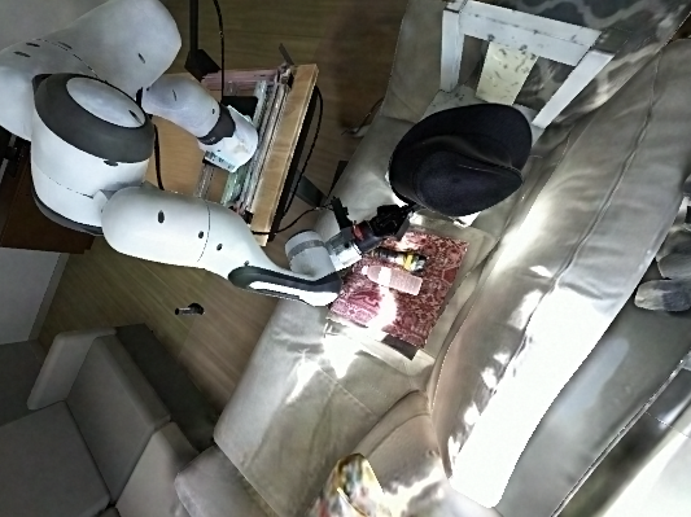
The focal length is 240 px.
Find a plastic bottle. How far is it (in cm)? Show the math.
Position in the image: (393, 277)
Edges: (366, 269), (419, 287)
Size in pixels = √((419 - 366)² + (287 - 269)²) = 56 px
Actual size ≈ 17.8 cm
Depth = focal length · actual size / size in pixels = 240 · 17.8 / 56 = 76.3 cm
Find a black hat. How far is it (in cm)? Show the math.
Position in the image: (486, 149)
Edges: (450, 107), (472, 213)
Size in pixels = √((472 - 450)² + (213 - 107)²) = 108 px
Actual size ≈ 20.2 cm
Depth = focal length · actual size / size in pixels = 240 · 20.2 / 108 = 44.9 cm
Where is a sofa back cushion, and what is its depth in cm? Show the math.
Position in the image: (567, 246)
Edges: (448, 479), (686, 38)
Size in pixels = √((686 - 448)² + (479 - 38)²) = 501 px
Actual size ≈ 92.8 cm
Depth = focal length · actual size / size in pixels = 240 · 92.8 / 501 = 44.5 cm
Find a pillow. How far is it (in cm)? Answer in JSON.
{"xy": [437, 227], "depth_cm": 81.4}
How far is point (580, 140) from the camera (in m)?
0.547
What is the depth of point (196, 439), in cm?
145.5
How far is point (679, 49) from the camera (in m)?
0.433
